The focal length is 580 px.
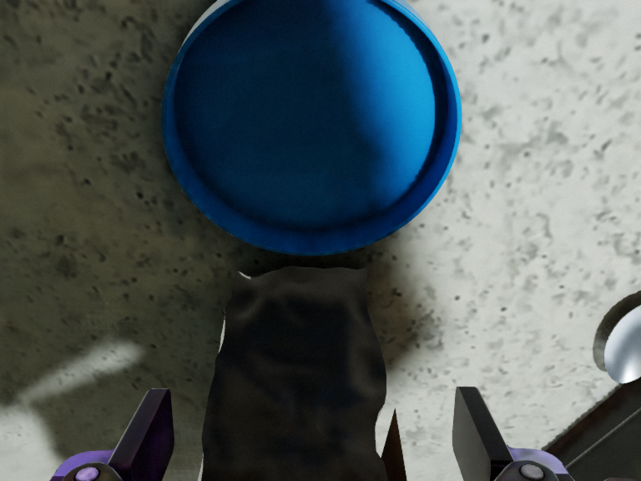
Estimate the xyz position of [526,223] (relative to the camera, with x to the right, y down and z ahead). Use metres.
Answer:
(0.081, -0.007, 0.228)

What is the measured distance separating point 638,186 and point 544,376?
108mm

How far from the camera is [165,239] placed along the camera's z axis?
0.747 ft

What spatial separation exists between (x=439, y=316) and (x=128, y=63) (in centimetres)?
16.3

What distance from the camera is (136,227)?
0.224 meters

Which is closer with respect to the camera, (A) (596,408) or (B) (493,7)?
(B) (493,7)

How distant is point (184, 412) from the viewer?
29.2 cm

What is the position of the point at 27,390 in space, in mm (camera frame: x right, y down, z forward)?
(-141, 72, 278)

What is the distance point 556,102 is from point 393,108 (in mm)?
56

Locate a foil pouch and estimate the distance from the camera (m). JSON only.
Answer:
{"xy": [298, 346], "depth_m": 0.201}

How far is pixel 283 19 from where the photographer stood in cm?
17.7

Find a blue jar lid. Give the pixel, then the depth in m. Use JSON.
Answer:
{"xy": [237, 126], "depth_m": 0.198}

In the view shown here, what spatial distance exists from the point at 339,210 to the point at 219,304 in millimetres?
70

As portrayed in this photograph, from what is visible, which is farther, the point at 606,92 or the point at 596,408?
the point at 596,408

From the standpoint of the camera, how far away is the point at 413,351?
10.63 inches

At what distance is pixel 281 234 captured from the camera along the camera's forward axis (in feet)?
0.720

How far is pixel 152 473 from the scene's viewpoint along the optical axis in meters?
0.154

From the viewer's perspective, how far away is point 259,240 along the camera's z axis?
0.212 m

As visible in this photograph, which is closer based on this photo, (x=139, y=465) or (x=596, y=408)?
(x=139, y=465)
